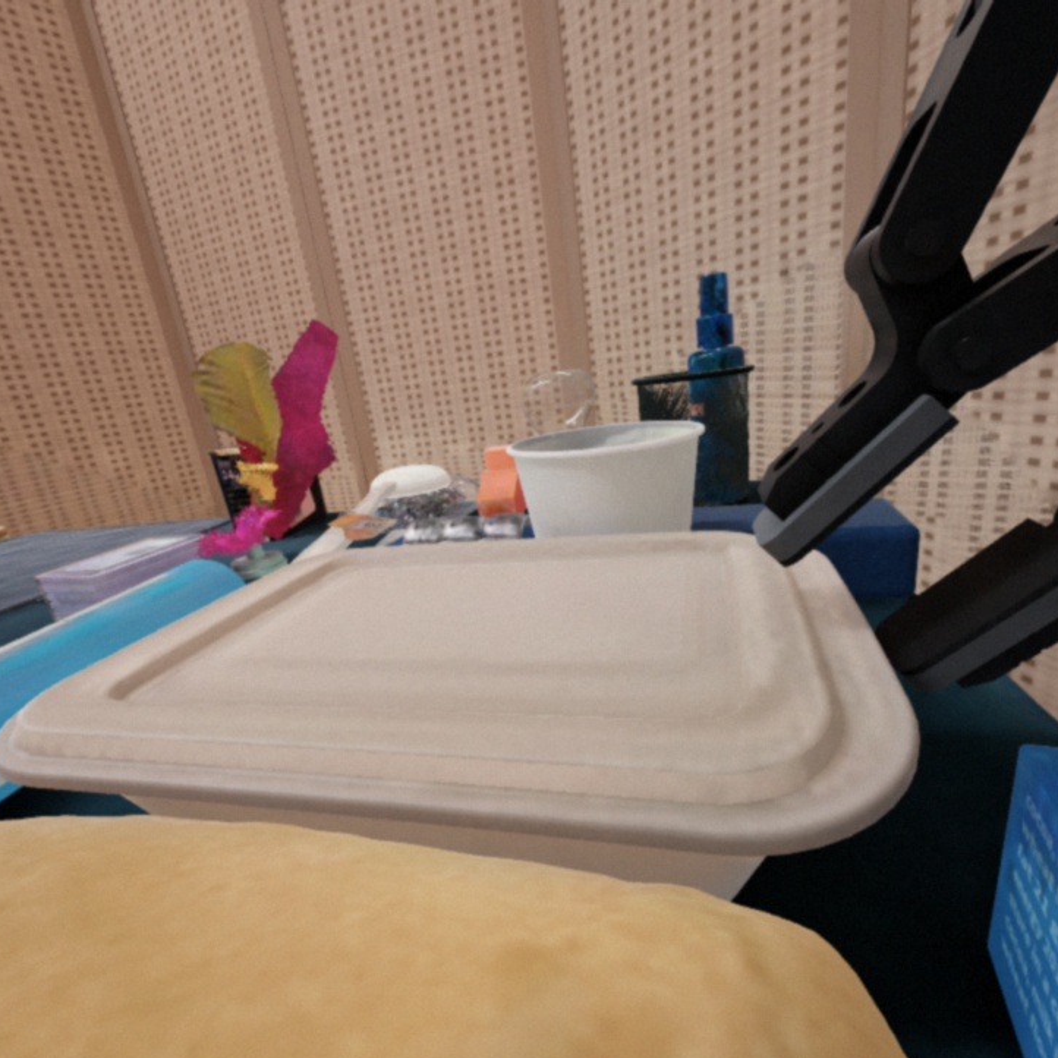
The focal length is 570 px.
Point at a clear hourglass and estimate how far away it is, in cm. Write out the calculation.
Pixel: (576, 393)
Opposite edges: (521, 407), (596, 394)
Span in the image = sqrt((596 - 521)**2 + (407 - 394)**2) = 76 px
Real span ~ 5.3 cm
Distance from the camera = focal length * real span / span in the image = 570 * 5.3 / 76 = 39.8 cm
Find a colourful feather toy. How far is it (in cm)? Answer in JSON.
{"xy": [236, 393], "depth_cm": 33.4}
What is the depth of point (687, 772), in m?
0.077
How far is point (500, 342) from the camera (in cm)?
105.9
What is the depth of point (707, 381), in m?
0.386
